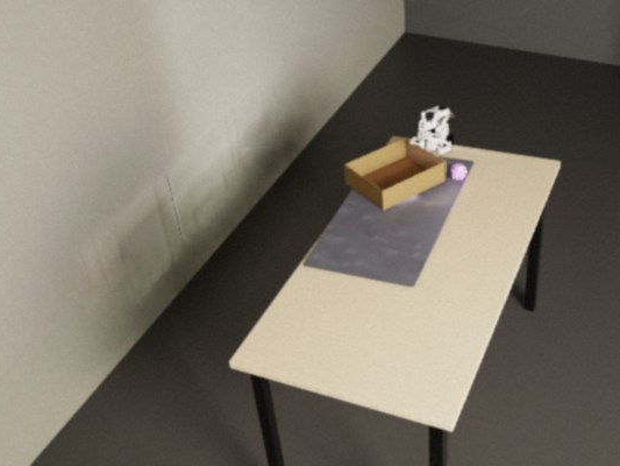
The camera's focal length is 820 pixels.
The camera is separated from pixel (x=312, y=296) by two hundred sixty-seven centimetres.
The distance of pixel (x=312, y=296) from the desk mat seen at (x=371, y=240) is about thirty-four centimetres.
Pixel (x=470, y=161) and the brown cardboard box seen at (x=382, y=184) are thirty-eight centimetres apart.
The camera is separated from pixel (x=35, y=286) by three hundred centimetres.
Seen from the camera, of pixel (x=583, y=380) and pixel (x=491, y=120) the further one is pixel (x=491, y=120).
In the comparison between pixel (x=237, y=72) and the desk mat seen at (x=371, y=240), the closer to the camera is the desk mat seen at (x=371, y=240).
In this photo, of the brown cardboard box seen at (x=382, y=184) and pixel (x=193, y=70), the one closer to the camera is the brown cardboard box seen at (x=382, y=184).
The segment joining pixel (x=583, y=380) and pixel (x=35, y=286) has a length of two hundred fourteen centimetres.
